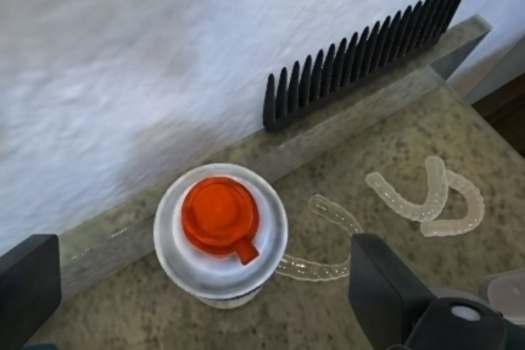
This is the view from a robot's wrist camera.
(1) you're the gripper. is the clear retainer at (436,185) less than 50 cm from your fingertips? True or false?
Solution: true
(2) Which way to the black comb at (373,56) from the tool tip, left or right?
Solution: right
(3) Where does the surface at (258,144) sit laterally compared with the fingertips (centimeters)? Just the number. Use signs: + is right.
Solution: 2.3
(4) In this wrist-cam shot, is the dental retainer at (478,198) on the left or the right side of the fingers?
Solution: right
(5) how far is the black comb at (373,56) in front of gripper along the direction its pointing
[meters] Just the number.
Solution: 0.129
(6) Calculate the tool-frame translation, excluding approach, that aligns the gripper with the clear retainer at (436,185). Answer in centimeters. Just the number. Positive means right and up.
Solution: 17.1, -2.4
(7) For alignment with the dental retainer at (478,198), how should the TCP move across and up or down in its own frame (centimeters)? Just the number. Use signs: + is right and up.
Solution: 20.2, -3.2
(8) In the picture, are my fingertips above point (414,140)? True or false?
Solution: false
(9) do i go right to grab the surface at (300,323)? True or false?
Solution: true
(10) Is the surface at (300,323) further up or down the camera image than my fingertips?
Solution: down
